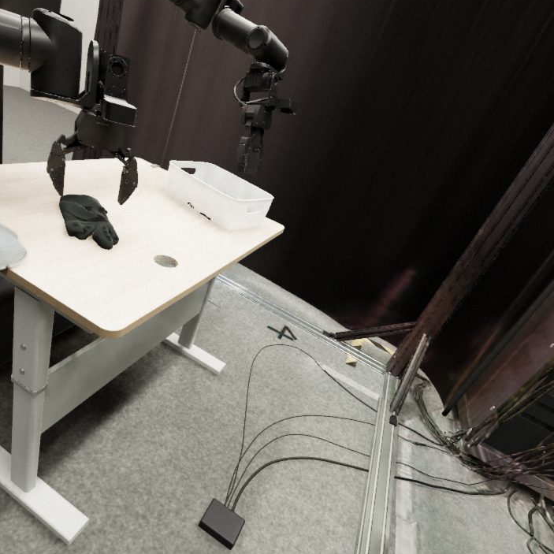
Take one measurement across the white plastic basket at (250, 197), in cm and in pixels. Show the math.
Real size: about 30.2 cm
Edge pixels: (167, 171), (263, 219)
Size in the image = sqrt((263 - 167)^2 + (219 - 171)^2) = 107 px
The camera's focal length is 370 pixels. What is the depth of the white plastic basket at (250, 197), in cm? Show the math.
Depth = focal length * real size / size in the image = 370 * 30.2 / 107 = 104.4 cm
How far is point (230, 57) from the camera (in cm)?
204.9
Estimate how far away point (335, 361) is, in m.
1.774
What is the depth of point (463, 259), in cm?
149.7
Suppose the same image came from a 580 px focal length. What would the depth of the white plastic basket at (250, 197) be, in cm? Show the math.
Depth = focal length * real size / size in the image = 580 * 30.2 / 107 = 163.7 cm
